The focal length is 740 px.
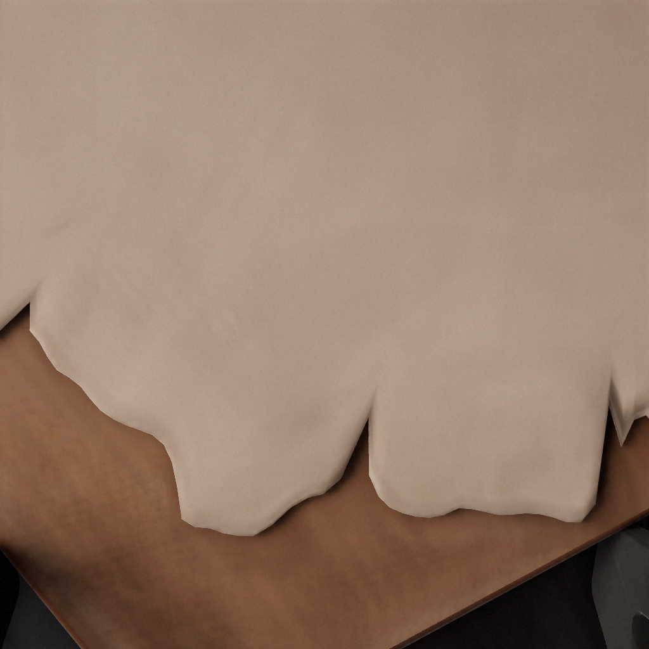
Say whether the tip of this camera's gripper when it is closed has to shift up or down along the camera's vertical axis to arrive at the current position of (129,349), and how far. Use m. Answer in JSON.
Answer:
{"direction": "up", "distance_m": 0.033}

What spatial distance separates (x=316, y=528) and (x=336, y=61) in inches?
2.45

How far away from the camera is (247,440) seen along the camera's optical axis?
0.326ft

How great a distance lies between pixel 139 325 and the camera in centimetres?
9.5

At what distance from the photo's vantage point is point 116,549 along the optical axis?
0.105m

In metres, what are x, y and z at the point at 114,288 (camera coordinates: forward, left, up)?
(0.094, 0.027, 0.005)

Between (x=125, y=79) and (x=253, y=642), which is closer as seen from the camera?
(x=125, y=79)

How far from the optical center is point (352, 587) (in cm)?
10.7

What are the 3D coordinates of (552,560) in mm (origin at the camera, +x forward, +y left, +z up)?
(107, -33, -34)

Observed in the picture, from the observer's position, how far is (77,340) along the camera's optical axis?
0.096 meters

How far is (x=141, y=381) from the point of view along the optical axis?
9.7 cm

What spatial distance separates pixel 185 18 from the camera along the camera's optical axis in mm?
86

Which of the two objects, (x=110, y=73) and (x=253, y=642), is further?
(x=253, y=642)

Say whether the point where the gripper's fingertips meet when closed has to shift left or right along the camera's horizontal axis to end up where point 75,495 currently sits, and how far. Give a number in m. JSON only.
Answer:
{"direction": "left", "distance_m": 0.031}

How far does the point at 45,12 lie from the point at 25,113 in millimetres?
12

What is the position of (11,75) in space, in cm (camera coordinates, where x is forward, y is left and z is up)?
(8.8, 3.7, 2.9)

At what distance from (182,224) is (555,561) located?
70 mm

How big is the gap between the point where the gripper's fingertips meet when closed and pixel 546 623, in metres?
0.049

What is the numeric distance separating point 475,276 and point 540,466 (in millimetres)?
28

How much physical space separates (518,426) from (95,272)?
59 mm

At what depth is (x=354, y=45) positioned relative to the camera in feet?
0.287

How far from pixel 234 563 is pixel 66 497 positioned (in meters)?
0.025

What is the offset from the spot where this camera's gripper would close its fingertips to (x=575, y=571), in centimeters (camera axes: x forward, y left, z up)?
(1.4, -4.7, -0.8)

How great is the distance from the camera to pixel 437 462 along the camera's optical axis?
3.95 inches
